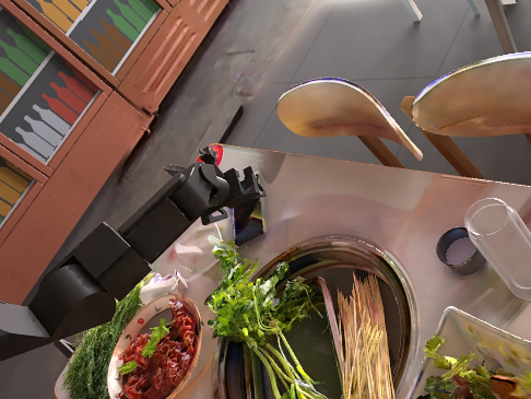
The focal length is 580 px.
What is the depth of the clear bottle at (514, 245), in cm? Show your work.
Actual size ≈ 6.2 cm
Opposite edges: (490, 265), (530, 233)
Size in the image = sqrt((530 - 490)^2 + (265 - 233)^2) = 51 px
Distance = focal length * actual size / size in the image = 580 * 6.2 / 51 = 70.5 cm
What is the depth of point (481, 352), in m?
0.749
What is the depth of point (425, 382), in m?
0.734
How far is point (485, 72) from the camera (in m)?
0.978
